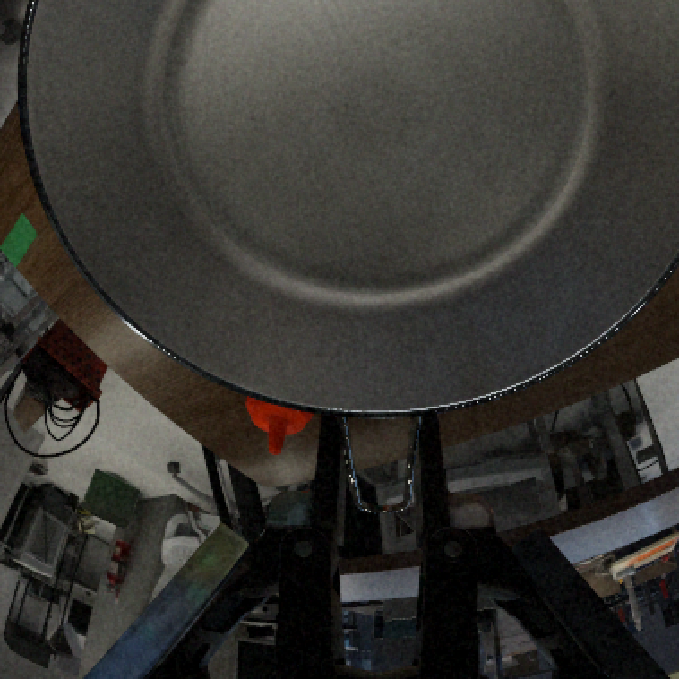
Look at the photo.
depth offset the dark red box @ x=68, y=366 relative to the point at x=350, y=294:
104.9 cm
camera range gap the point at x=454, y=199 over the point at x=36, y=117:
2.9 cm
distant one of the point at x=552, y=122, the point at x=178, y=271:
The point at x=178, y=271
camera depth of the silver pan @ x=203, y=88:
6.8 cm
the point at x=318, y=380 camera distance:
10.0 cm
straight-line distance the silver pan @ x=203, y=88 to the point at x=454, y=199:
6.0 cm
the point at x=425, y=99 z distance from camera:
6.7 cm
